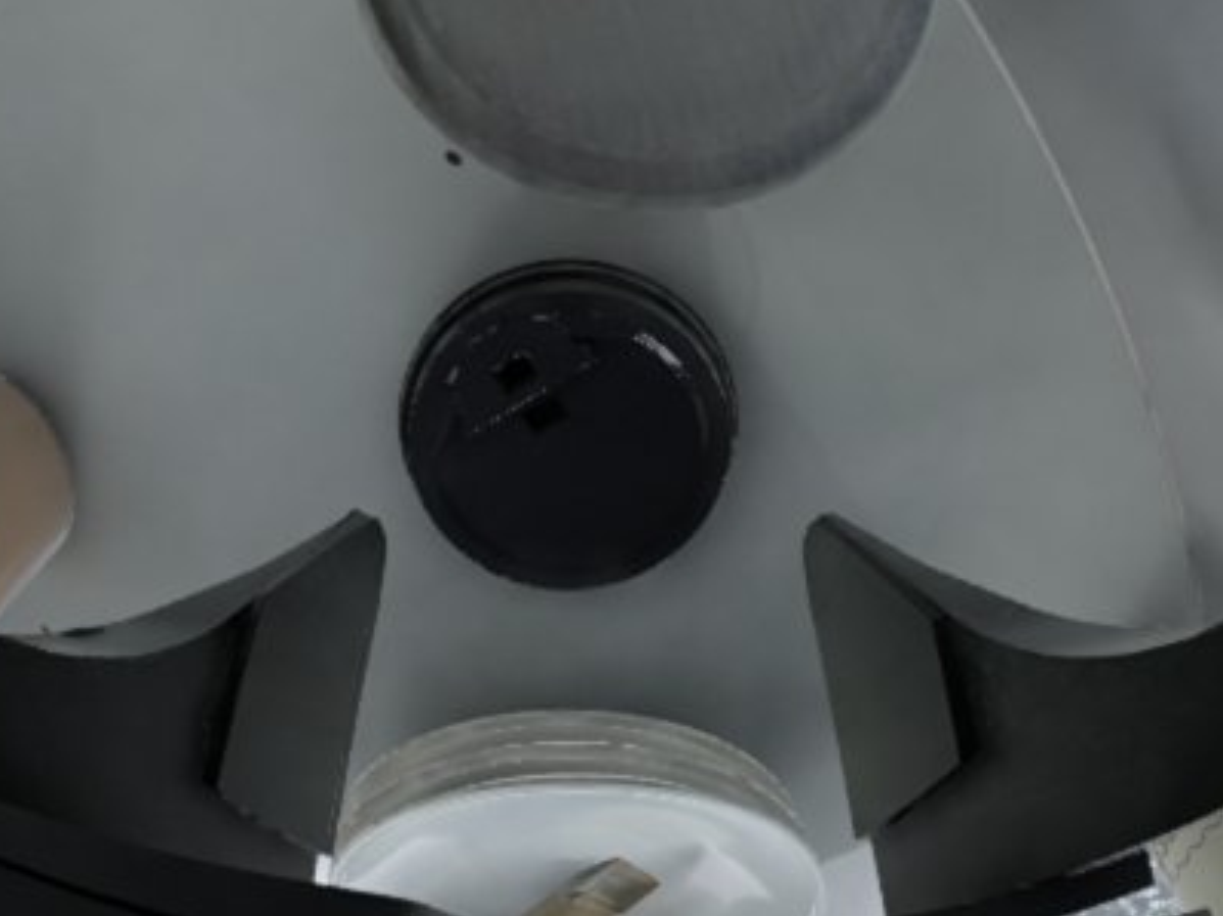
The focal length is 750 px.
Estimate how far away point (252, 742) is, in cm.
8.4
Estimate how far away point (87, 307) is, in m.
0.18
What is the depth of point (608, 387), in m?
0.18
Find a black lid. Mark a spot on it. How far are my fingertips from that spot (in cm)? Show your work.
Where the fingertips would meet: pixel (590, 513), depth ≈ 14.3 cm
Black lid: pixel (544, 458), depth ≈ 18.6 cm
Forward = object depth - fingertip depth = 18.6 - 14.3 = 4.3 cm
Right of the fingertips ≈ -1.2 cm
Down from the fingertips ≈ -0.6 cm
Total distance = √(forward² + right² + down²) = √(4.3² + (-1.2)² + (-0.6)²) = 4.5 cm
